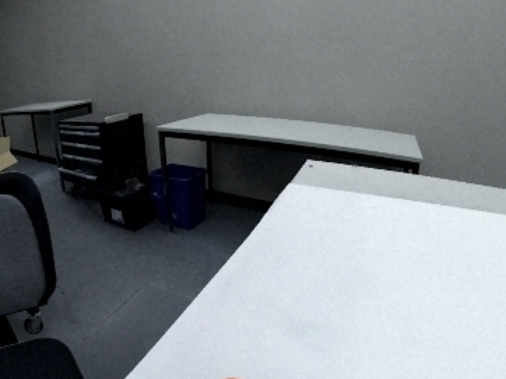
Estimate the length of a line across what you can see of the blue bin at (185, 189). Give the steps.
Actual size ≈ 48.1 cm
Edges: (183, 229), (187, 165)
Size in the image = √((187 - 183)² + (229 - 165)²) = 64 px
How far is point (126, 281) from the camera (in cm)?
162.0
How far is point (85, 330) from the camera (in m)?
1.24
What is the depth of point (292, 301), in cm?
23.5
